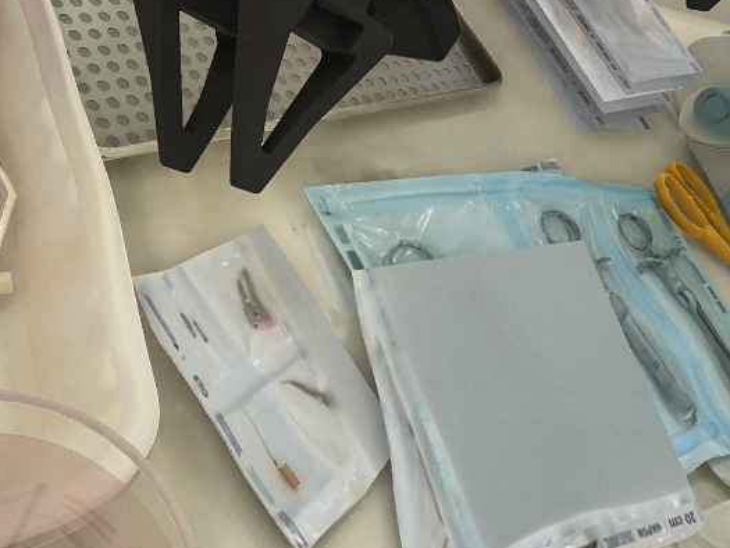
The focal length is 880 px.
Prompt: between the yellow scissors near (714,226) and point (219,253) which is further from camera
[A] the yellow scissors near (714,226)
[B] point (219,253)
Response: [A]

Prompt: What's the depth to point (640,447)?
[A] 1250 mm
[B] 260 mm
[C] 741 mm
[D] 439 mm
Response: [D]

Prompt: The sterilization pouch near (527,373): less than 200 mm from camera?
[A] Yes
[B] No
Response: [B]

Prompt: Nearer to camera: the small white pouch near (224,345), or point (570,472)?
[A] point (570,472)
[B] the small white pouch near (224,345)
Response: [B]

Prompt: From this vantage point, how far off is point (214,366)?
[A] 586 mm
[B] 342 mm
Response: [B]

